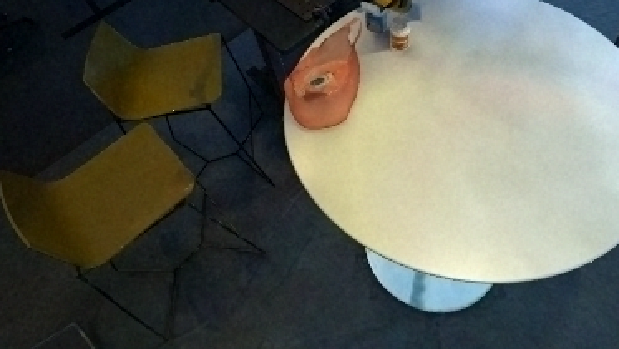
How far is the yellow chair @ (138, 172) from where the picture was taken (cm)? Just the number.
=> 153
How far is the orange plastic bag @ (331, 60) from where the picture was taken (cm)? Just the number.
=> 117
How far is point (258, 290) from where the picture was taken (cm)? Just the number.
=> 201
